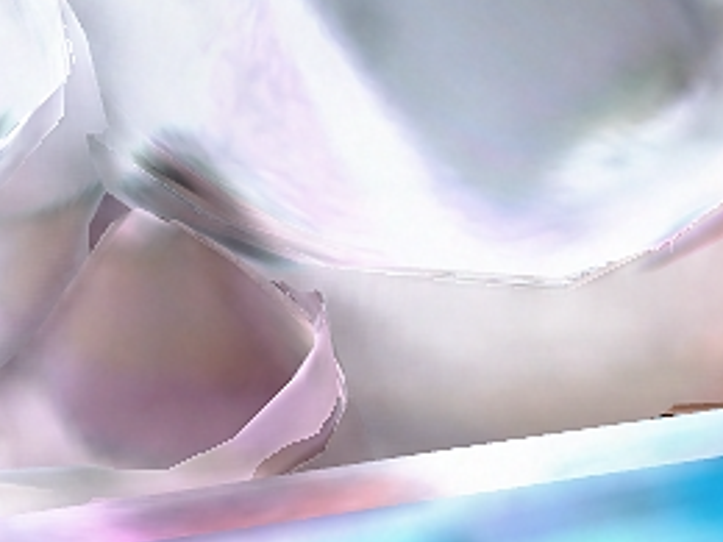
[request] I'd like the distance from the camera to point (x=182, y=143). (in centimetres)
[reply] 17.3cm
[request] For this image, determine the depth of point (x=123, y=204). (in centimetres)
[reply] 17.3cm
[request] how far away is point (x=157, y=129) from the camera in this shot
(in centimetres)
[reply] 17.3cm
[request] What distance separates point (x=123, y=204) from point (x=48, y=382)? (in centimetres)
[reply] 1.9cm
